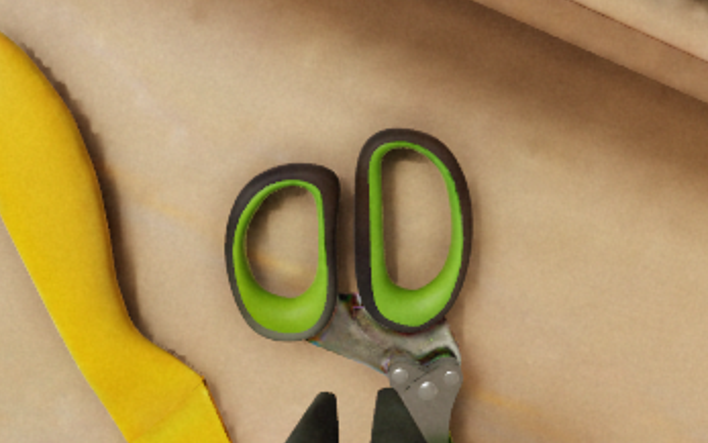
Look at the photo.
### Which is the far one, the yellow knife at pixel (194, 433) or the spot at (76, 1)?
yellow knife at pixel (194, 433)

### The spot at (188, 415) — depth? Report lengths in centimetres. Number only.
24.6

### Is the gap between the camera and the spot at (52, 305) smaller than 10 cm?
nope

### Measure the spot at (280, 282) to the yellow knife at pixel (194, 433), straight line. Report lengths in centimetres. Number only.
5.9

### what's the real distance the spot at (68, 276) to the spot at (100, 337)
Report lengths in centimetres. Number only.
2.2

